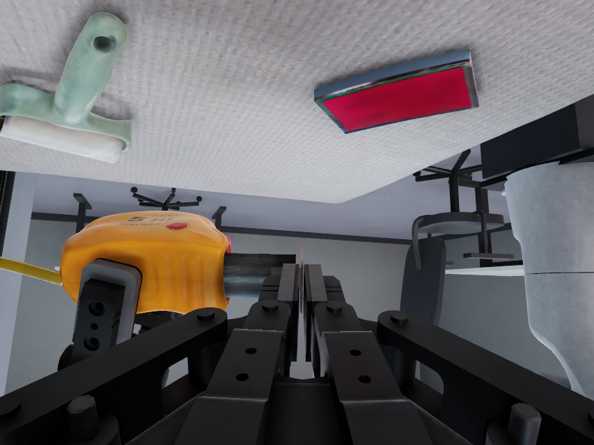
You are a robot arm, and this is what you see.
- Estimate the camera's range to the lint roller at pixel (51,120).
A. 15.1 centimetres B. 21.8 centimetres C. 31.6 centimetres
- C
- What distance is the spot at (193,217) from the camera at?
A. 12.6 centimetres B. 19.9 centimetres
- B
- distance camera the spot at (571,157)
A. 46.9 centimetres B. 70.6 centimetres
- A
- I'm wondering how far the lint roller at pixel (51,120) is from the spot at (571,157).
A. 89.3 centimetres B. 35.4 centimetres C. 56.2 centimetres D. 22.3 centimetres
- C
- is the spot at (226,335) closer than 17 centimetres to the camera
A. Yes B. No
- A
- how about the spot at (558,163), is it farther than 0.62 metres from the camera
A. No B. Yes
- A
